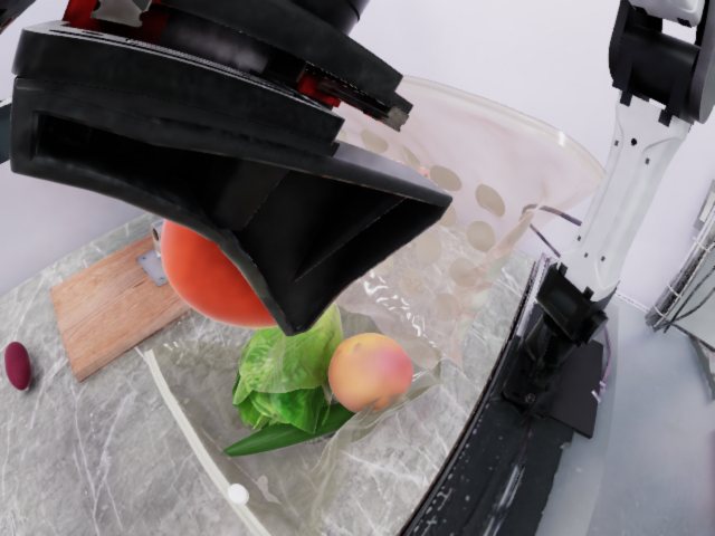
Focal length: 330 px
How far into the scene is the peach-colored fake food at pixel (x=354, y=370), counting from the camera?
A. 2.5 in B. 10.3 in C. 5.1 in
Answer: B
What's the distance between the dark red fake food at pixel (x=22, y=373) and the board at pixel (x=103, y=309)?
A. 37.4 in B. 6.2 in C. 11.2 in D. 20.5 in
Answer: B
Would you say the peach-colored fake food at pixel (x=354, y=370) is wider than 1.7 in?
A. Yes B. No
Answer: A
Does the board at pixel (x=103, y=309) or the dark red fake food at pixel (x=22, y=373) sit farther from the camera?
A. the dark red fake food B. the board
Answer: B
